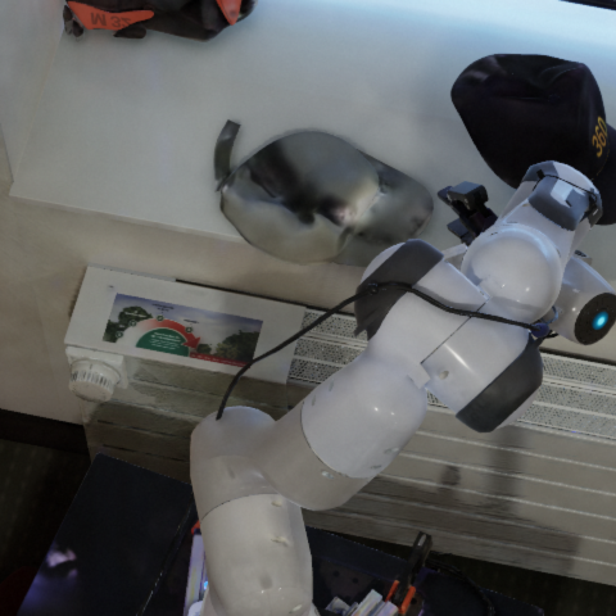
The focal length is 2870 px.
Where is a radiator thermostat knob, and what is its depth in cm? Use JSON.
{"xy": [89, 376], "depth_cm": 380.6}
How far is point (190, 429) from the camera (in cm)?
396.6
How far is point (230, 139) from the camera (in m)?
3.760
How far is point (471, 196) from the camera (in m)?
3.497
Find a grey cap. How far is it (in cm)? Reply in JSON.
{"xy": [286, 182], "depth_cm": 372.1}
